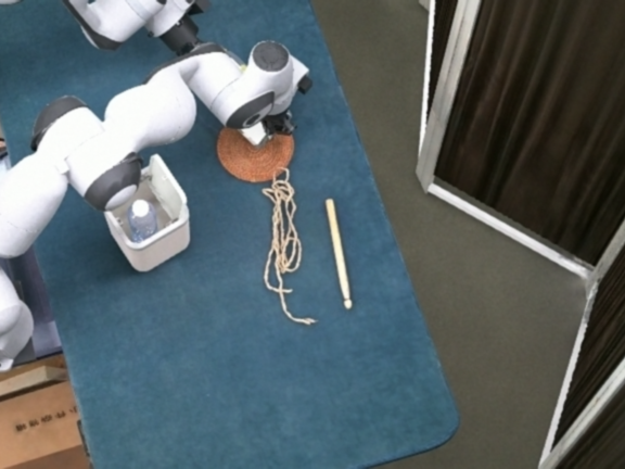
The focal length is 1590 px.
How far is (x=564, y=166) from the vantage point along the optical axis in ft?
11.575

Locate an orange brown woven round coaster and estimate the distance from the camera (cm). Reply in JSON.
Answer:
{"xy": [262, 161], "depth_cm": 330.7}

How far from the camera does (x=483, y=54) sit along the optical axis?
3.303 m

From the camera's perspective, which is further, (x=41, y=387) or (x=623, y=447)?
(x=41, y=387)

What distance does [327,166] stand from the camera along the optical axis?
3312 millimetres

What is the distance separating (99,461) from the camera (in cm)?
308.4

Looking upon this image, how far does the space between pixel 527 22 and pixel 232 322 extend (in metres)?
0.829

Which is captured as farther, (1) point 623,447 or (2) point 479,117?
(2) point 479,117

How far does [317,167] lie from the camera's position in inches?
130.33

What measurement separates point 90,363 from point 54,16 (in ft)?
2.548

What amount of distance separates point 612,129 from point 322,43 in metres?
0.638

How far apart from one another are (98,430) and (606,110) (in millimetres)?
1194

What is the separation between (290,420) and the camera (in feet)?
10.250

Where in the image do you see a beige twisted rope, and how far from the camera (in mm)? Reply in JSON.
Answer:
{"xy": [278, 262], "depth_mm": 3231}

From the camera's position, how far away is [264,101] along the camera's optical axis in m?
3.004

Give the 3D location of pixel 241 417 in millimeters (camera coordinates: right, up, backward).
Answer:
(-139, -359, -3123)

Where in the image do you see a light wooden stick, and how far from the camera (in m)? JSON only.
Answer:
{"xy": [333, 222], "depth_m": 3.252}

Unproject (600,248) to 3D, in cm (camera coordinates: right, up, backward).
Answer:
(68.2, -3.2, -378.3)

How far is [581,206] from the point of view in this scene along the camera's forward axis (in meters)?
3.650

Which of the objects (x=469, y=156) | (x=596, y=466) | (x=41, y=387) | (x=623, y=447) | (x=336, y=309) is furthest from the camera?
(x=469, y=156)
